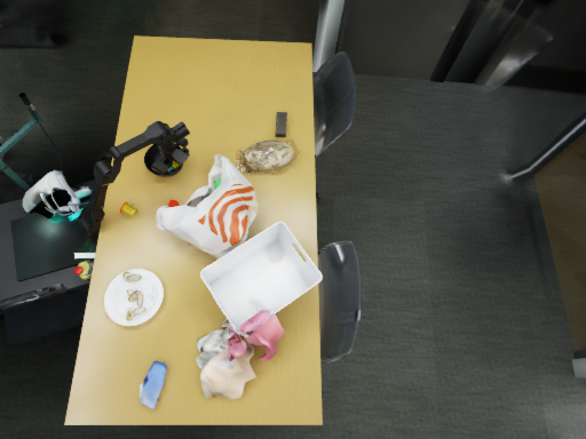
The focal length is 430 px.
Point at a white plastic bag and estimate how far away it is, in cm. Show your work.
Pixel: (222, 218)
Opposite edges: (185, 241), (248, 180)
Apparent span = √((248 - 185)² + (241 - 180)²) = 88 px
Actual span ≈ 35.9 cm
Depth = focal length × actual span / apparent span = 430 × 35.9 / 88 = 175.4 cm
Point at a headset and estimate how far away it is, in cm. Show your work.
Pixel: (52, 204)
Opposite edges: (31, 213), (70, 188)
Apparent span = √((70 - 31)² + (213 - 188)²) = 46 px
Actual span ≈ 18.7 cm
Depth = focal length × actual span / apparent span = 430 × 18.7 / 46 = 174.8 cm
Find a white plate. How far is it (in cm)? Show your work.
Pixel: (118, 298)
Opposite edges: (111, 318), (155, 275)
Apparent span = √((155 - 111)² + (318 - 275)²) = 62 px
Actual span ≈ 22.7 cm
Depth = focal length × actual span / apparent span = 430 × 22.7 / 62 = 157.4 cm
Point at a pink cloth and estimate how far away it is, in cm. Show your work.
Pixel: (270, 330)
Opposite edges: (252, 344), (280, 324)
Apparent span = √((280 - 252)² + (344 - 324)²) = 34 px
Actual span ≈ 12.2 cm
Depth = focal length × actual span / apparent span = 430 × 12.2 / 34 = 154.3 cm
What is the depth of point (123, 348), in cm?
163.4
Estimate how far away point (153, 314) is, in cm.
168.7
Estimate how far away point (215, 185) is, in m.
1.84
